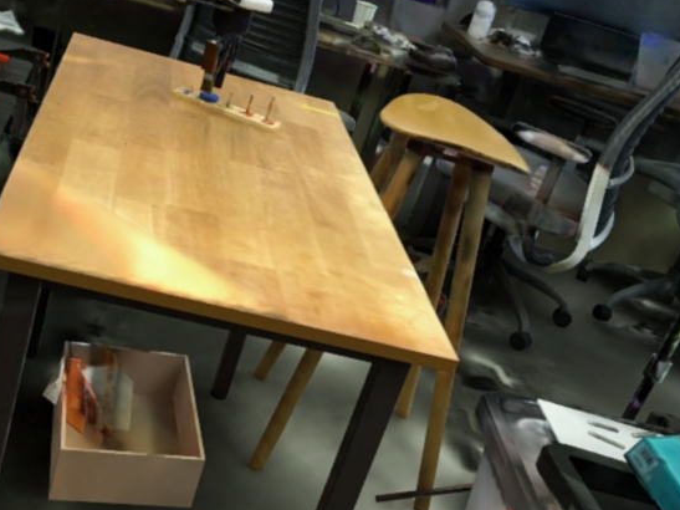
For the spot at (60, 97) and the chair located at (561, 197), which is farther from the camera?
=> the chair located at (561, 197)
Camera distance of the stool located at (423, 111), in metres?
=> about 2.40 metres
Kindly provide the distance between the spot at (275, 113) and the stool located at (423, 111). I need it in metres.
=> about 0.42 metres
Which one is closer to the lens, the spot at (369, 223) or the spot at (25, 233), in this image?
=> the spot at (25, 233)
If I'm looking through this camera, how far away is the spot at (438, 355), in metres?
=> about 1.30 metres
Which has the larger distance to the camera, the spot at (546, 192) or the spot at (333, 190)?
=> the spot at (546, 192)
